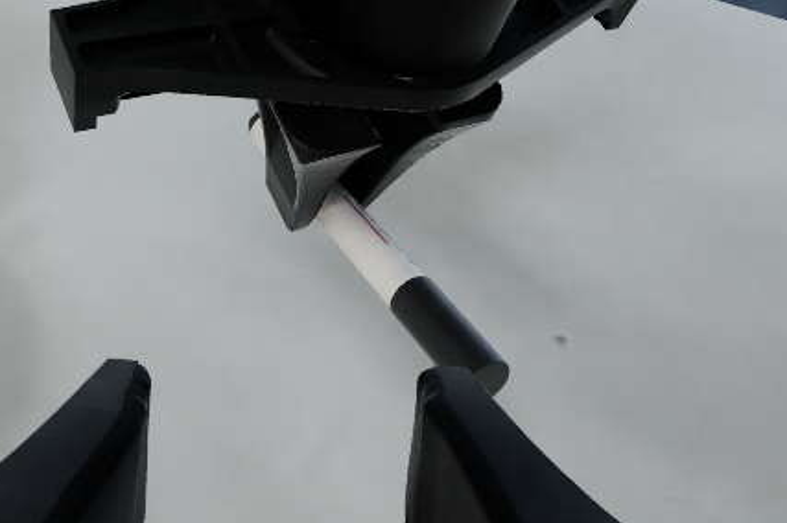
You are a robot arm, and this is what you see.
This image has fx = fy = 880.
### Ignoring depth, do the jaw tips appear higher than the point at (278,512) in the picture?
Yes.

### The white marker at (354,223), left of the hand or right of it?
Right, that's it.

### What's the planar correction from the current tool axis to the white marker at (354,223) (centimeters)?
It's 1.7 centimeters right and 2.8 centimeters down in the gripper's frame.

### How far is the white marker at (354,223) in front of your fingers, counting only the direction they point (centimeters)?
13.7 centimeters in the pointing direction.

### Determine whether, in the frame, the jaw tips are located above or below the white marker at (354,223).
In the frame, the jaw tips are below the white marker at (354,223).

